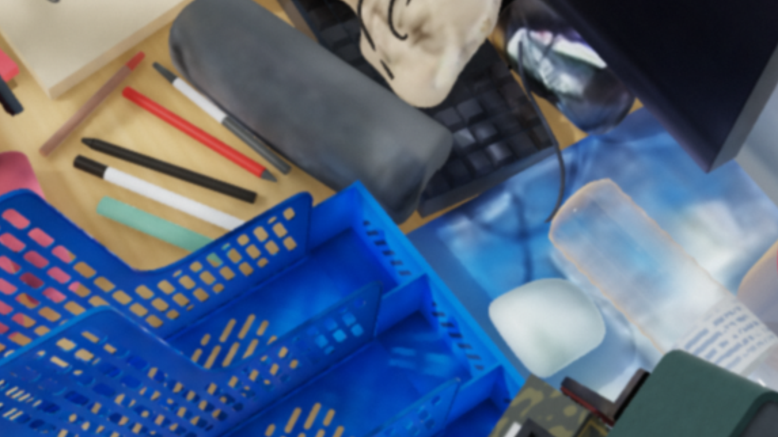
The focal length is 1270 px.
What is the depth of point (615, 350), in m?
0.860
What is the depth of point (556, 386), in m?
0.845
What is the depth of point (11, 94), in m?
0.684
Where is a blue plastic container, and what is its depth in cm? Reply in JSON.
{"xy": [390, 371], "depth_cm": 85.7}
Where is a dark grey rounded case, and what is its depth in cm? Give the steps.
Pixel: (261, 54)
Edge pixels: (175, 17), (426, 183)
Size in the image = √((426 - 175)² + (183 - 17)²) = 301 px
Real size ≈ 22.1 cm
Depth = focal length × real size / size in the image = 1270 × 22.1 / 301 = 93.2 cm
